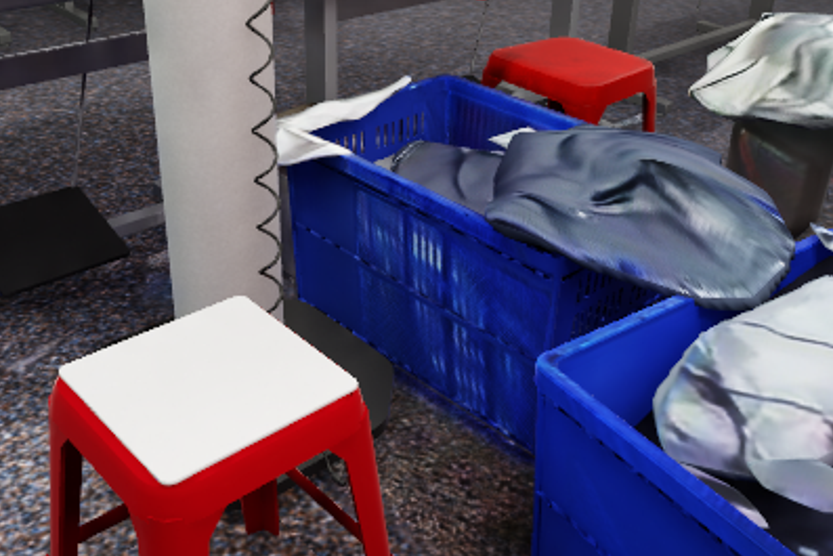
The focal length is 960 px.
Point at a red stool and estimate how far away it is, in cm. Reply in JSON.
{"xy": [571, 76], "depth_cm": 200.1}
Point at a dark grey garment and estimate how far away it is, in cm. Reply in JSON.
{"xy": [565, 202], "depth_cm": 145.7}
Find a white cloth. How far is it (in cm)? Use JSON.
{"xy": [290, 126], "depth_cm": 181.1}
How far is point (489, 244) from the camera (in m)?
1.551
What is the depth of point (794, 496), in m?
1.084
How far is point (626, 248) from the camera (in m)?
1.392
